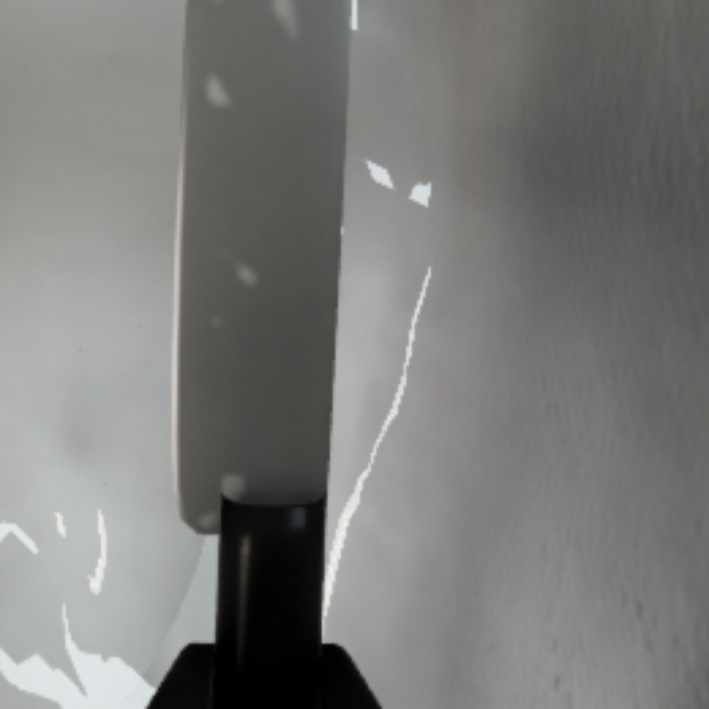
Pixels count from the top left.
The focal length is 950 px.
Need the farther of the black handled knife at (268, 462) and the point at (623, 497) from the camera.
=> The point at (623, 497)
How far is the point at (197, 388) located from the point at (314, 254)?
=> 1.6 cm
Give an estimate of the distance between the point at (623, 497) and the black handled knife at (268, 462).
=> 6.8 cm
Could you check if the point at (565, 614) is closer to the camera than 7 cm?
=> Nope
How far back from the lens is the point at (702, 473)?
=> 12.4 cm
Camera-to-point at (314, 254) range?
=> 8.5 cm
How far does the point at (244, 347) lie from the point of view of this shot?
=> 8.7 cm
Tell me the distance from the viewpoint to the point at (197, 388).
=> 8.8 cm
